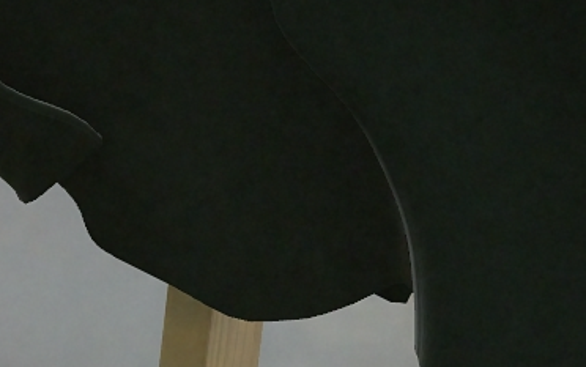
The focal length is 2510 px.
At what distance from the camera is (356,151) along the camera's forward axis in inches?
28.08

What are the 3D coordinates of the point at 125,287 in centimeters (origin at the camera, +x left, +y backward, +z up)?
(6.5, -97.2, -4.0)

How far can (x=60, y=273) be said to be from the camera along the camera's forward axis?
98.0cm

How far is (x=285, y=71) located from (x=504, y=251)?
0.334 feet

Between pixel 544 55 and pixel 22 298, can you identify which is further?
pixel 22 298

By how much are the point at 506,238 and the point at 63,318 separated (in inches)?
15.13

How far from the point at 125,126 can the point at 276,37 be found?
4.9 centimetres

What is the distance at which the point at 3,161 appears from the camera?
699 millimetres

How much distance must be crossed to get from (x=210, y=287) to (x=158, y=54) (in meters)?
0.07

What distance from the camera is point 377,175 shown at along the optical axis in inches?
28.32

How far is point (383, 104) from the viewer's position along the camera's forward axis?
64.3 cm

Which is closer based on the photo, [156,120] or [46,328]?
[156,120]

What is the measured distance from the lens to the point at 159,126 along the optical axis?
0.70 meters

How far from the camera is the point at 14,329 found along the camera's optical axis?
39.09 inches

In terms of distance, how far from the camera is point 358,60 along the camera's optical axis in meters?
0.65

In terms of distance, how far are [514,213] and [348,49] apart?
0.199 ft

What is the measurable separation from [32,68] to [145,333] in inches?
11.65

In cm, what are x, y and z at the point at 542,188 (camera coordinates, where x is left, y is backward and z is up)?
(-6.3, -63.4, -0.1)

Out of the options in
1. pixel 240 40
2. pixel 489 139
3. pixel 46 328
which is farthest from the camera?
pixel 46 328

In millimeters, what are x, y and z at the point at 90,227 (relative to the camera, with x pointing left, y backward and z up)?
(58, -721, -13)

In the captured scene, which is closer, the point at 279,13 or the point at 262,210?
the point at 279,13

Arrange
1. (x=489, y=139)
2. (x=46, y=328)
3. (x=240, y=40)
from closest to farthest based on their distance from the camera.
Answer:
(x=489, y=139) → (x=240, y=40) → (x=46, y=328)

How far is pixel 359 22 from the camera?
64.5cm
